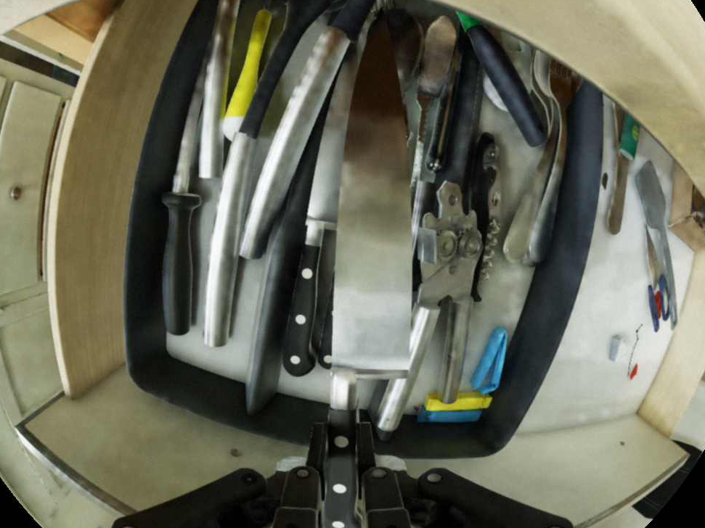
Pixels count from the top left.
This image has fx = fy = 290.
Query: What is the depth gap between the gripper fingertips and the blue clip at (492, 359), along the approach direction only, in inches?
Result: around 3.4 inches
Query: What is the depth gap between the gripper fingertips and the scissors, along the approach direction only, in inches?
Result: around 3.6 inches
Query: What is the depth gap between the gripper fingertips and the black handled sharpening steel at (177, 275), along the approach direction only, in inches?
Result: around 2.3 inches
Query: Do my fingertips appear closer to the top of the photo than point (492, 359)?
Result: no
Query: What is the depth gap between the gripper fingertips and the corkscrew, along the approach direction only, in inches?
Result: around 2.4 inches
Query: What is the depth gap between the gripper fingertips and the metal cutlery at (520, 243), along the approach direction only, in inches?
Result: around 2.8 inches
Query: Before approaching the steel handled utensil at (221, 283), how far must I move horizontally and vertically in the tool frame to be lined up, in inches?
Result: left: 3.3 inches, up: 2.9 inches
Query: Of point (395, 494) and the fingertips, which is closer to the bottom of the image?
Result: point (395, 494)
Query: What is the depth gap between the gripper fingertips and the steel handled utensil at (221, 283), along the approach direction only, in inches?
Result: around 2.4 inches
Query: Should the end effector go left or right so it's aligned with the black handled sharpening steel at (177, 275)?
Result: left
